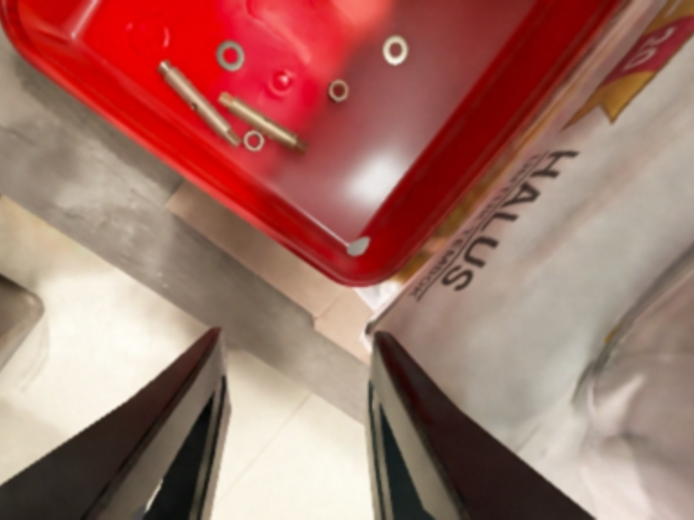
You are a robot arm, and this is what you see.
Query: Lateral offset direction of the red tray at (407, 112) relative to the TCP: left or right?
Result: right
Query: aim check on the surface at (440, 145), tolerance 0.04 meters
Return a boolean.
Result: false
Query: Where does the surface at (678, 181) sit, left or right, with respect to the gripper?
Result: right
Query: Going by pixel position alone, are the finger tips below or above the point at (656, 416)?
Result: above
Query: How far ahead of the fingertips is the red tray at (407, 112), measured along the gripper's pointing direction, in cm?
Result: 19.7 centimeters
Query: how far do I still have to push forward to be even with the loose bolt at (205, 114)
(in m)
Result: 0.163 meters
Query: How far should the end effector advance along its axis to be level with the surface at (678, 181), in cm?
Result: 5.1 centimeters
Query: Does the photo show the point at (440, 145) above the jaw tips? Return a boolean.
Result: true
